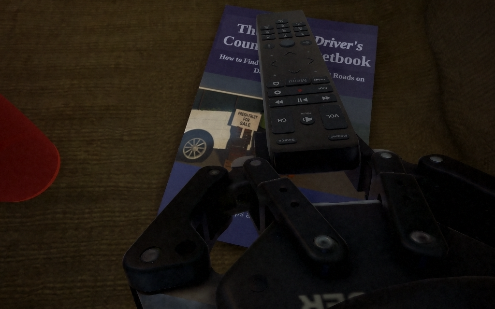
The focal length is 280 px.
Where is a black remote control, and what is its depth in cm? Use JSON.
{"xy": [313, 105], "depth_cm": 15.2}
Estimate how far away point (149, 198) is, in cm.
22.5
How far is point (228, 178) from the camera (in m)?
0.118
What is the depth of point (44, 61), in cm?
26.3
